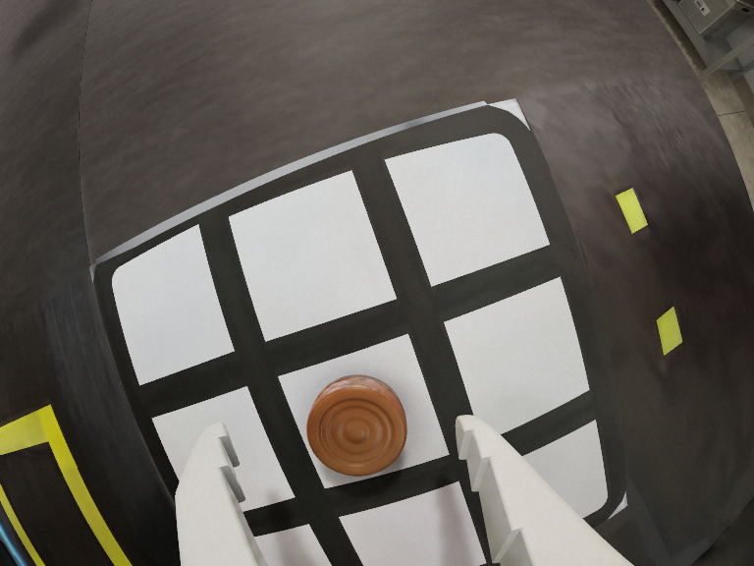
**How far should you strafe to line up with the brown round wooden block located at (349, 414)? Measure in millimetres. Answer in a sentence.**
Measured sideways from the fingers, the position of the brown round wooden block located at (349, 414) is 16mm to the left.

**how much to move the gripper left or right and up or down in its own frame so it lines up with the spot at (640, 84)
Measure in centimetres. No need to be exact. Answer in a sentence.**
In the gripper's frame, pointing the fingers straight at the spot at (640, 84) calls for a shift of 13cm to the right and 11cm up.

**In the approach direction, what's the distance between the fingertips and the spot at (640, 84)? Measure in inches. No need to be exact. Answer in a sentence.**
The gripper's remaining advance to be level with the spot at (640, 84) is 4in.

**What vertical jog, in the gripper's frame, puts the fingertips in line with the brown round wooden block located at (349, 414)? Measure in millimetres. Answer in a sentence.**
The up/down move of the end effector in its own frame that lines it up with the brown round wooden block located at (349, 414) is 10mm down.

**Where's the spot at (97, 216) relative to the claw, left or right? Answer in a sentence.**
Aligning the TCP with the spot at (97, 216) requires a shift to the left.

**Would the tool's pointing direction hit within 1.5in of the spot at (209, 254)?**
no

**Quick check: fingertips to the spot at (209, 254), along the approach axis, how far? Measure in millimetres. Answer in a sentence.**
The forward offset of the spot at (209, 254) from the gripper's fingertips along the gripper's pointing direction is 52mm.

